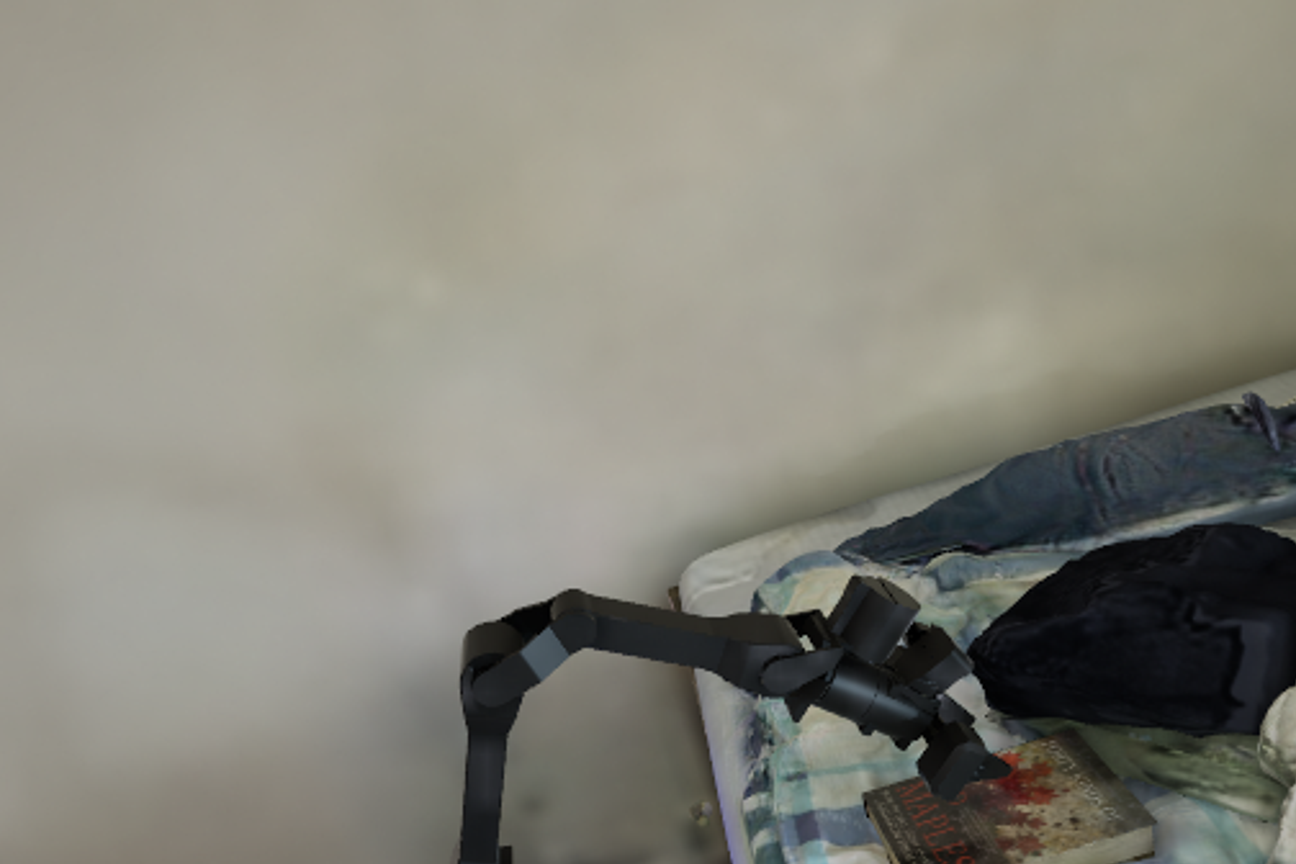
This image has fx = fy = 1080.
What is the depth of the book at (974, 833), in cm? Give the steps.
Actual size ~ 24.4 cm
Endpoints: (889, 859), (1125, 788)
Size in the image = sqrt((1125 - 889)**2 + (859 - 788)**2) = 246 px
Distance = focal length * actual size / size in the image = 1080 * 24.4 / 246 = 107.1 cm
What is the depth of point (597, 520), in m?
1.90
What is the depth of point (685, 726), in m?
2.11
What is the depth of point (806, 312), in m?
1.78
